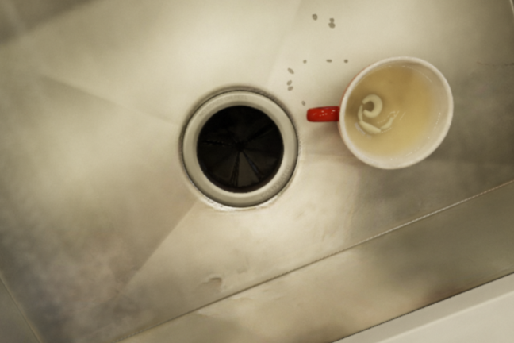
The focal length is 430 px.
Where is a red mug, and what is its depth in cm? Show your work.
Location: (420, 101)
Opposite edges: (348, 147), (444, 76)
Size in pixels = sqrt((444 - 348)^2 + (147 - 76)^2) = 119 px
Real size: about 9.3 cm
Depth = focal length * real size / size in pixels = 430 * 9.3 / 119 = 33.6 cm
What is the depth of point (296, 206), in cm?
44.7
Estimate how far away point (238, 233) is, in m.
0.453
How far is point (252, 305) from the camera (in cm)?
41.9
